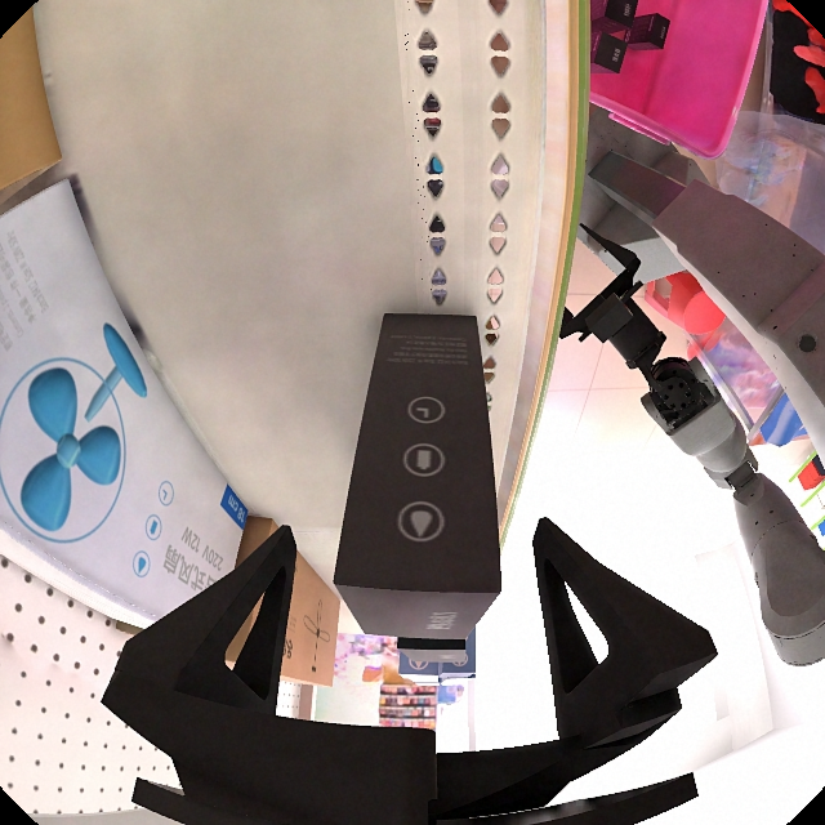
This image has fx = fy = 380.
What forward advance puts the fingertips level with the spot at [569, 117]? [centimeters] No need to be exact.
4cm
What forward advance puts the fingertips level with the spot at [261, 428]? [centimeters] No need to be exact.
10cm
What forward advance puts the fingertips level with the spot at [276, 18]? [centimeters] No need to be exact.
5cm
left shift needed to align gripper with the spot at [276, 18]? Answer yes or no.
yes
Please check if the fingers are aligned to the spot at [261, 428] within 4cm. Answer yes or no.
no
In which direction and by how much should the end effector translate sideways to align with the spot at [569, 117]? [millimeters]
53mm right
